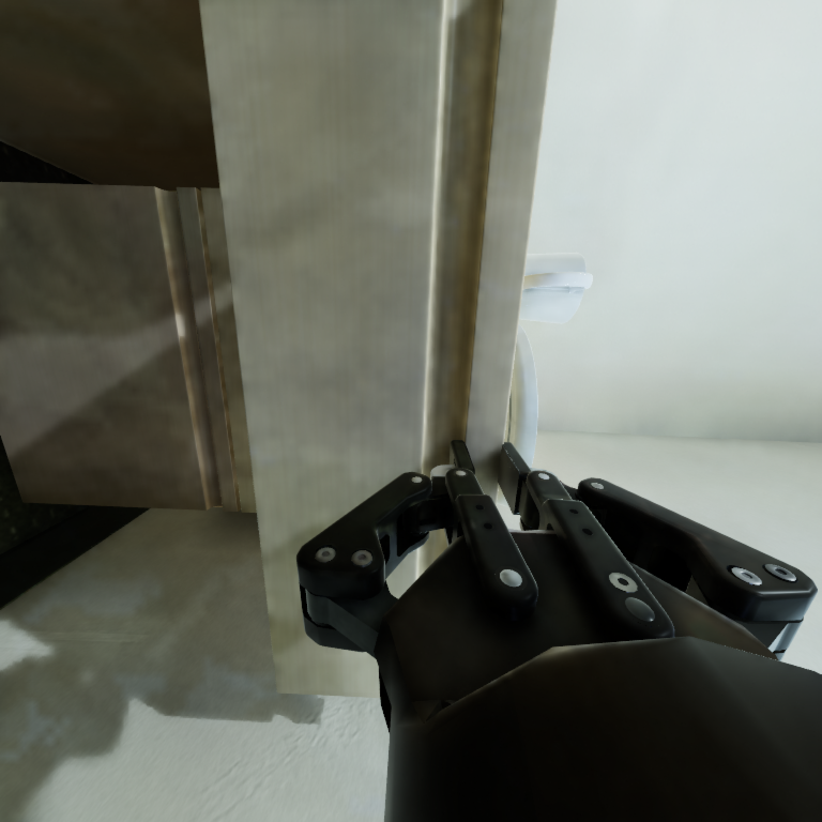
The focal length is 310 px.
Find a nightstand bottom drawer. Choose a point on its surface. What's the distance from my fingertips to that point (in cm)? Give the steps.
Where the fingertips would meet: pixel (481, 457), depth ≈ 17.1 cm
Nightstand bottom drawer: pixel (96, 390), depth ≈ 37.6 cm
Forward = object depth - fingertip depth = 37.6 - 17.1 = 20.5 cm
Right of the fingertips ≈ -42.5 cm
Down from the fingertips ≈ -5.1 cm
Straight-line distance = √(forward² + right² + down²) = √(20.5² + (-42.5)² + (-5.1)²) = 47.5 cm
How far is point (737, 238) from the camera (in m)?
0.98
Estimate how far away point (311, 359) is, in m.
0.15
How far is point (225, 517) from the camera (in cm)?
56.7
